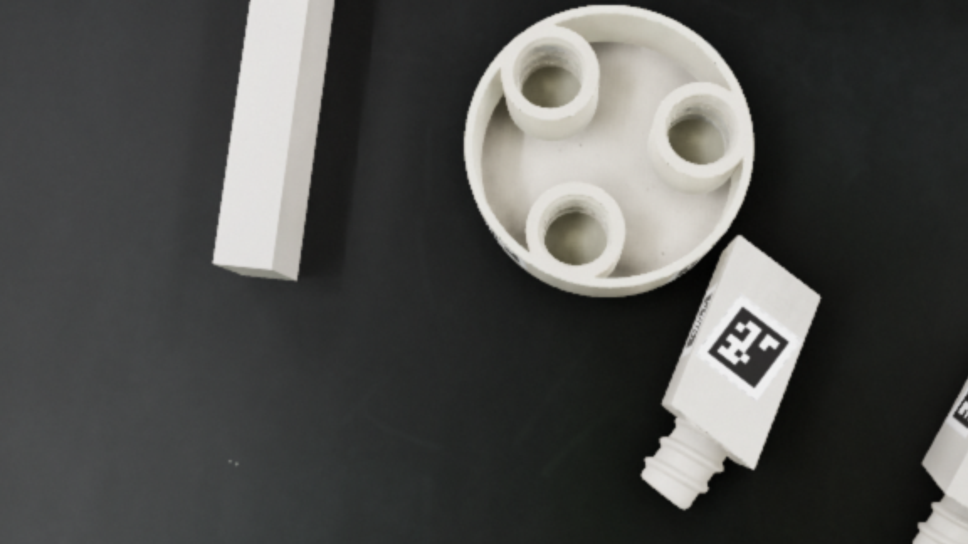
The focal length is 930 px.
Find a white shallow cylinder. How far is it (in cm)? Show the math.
Position in the image: (582, 185)
Edges: (505, 250), (710, 45)
Apparent size = √((710 − 505)² + (250 − 45)²) = 290 px
Actual size ≈ 10.0 cm
Distance from the camera = focal length × actual size / apparent size = 930 × 10.0 / 290 = 32.1 cm
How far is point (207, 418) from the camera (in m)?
0.336
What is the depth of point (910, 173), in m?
0.347
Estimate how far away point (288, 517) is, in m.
0.333
